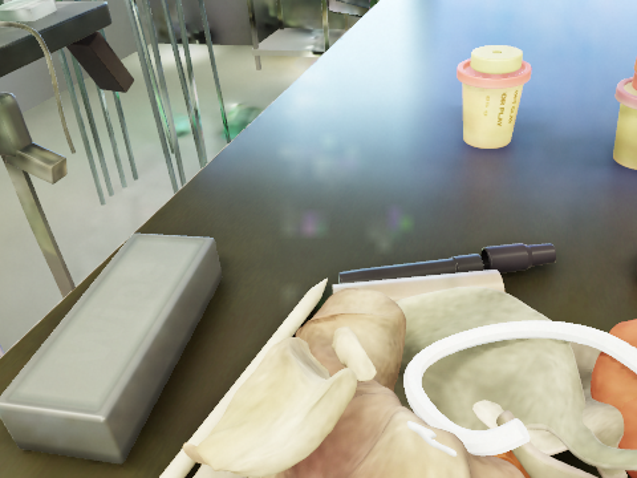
The distance from the camera to pixel (353, 464) comes out to 18.3 centimeters.
The camera is separated from pixel (518, 198) by 38.9 centimeters.
The range from the camera to the block at (150, 304) is 27.6 centimeters.
The small yellow disc at (489, 59) sits 41.5 centimeters from the camera.
